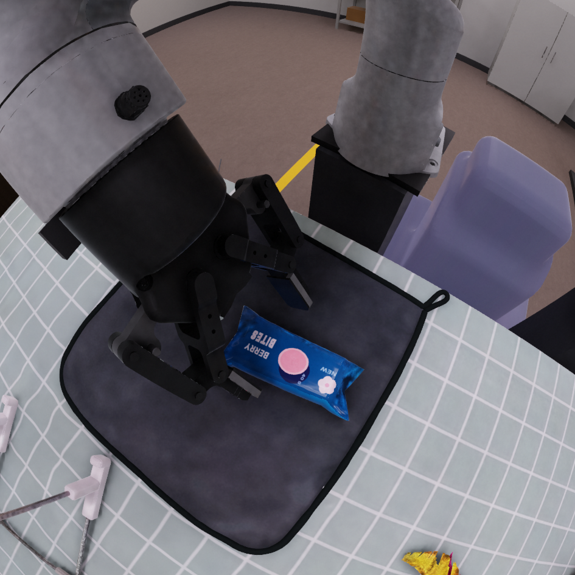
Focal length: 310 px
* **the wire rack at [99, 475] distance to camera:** 202 mm
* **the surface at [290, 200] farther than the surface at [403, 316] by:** 1031 mm
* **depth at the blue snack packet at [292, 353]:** 236 mm
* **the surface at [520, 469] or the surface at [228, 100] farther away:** the surface at [228, 100]
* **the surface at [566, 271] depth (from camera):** 1198 mm
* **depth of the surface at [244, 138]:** 1519 mm
